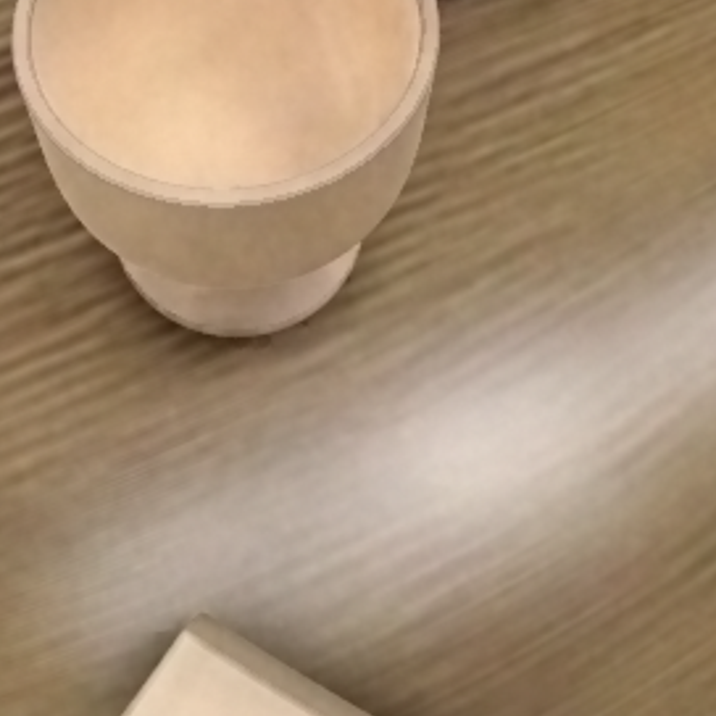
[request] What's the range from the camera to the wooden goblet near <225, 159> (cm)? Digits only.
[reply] 11.5
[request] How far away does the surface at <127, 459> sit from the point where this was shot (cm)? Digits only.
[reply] 12.5
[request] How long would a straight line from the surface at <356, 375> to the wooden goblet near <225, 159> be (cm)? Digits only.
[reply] 4.0
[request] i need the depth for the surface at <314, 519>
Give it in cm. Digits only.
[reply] 12.7
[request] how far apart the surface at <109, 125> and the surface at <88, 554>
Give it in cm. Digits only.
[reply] 6.5
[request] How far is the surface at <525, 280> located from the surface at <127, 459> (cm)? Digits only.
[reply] 7.1
